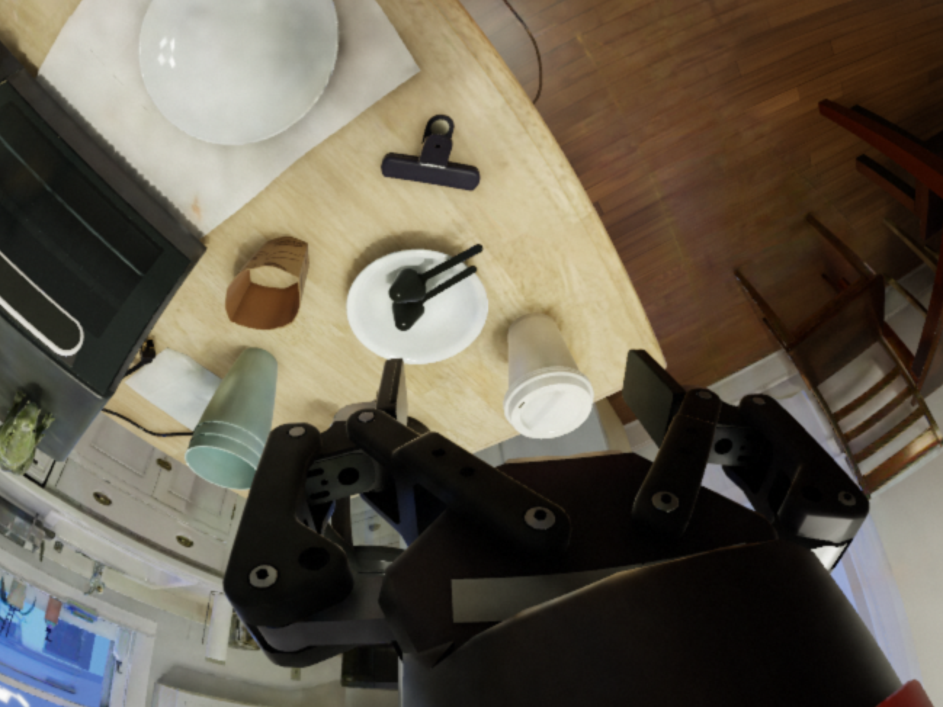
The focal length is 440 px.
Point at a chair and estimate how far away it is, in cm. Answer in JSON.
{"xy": [828, 334], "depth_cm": 111.3}
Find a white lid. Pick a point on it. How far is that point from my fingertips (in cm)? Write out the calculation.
Where the fingertips would meet: at (514, 362), depth ≈ 17.3 cm
White lid: at (544, 394), depth ≈ 39.9 cm
Forward = object depth - fingertip depth = 39.9 - 17.3 = 22.6 cm
Right of the fingertips ≈ 6.2 cm
Down from the fingertips ≈ 3.1 cm
Straight-line distance = √(forward² + right² + down²) = √(22.6² + 6.2² + 3.1²) = 23.6 cm
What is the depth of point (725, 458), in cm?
11.5
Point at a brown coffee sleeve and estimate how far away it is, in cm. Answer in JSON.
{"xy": [286, 250], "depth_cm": 37.5}
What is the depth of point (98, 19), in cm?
20.7
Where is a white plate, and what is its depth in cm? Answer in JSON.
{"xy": [265, 31], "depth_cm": 24.9}
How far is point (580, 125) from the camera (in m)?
1.119
